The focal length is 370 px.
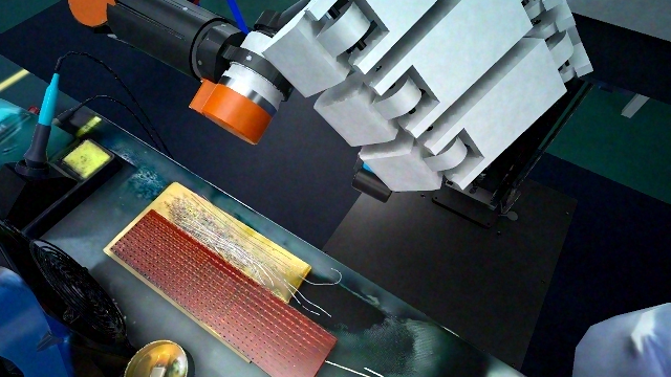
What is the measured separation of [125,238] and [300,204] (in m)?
0.936

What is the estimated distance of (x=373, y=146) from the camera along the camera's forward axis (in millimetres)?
167

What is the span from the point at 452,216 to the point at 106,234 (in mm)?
794

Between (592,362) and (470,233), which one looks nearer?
(470,233)

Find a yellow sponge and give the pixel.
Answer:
(84, 155)

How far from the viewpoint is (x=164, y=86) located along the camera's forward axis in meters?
1.799

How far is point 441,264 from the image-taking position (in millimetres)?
924

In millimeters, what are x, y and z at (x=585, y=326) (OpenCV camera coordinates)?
(801, 442, 1187)

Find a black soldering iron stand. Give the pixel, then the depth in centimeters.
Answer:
(34, 217), 52.0 centimeters

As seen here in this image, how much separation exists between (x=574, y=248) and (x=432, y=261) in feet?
2.403

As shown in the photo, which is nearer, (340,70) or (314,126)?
(340,70)

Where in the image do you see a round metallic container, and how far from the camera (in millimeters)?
[144,358], 438 millimeters

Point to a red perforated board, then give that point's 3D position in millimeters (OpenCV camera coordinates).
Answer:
(290, 334), at (-53, 175, 444)

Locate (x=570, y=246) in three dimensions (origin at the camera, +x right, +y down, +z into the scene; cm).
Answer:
(84.7, 21.0, 133.3)

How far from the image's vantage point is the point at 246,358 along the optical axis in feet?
1.447

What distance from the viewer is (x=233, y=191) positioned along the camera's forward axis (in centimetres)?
147.4

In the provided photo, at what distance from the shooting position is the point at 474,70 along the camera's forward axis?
132 millimetres

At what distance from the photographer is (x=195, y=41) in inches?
15.66

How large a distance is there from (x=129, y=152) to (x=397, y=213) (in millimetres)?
654

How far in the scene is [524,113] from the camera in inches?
5.69

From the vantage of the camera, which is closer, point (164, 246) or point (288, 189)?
point (164, 246)
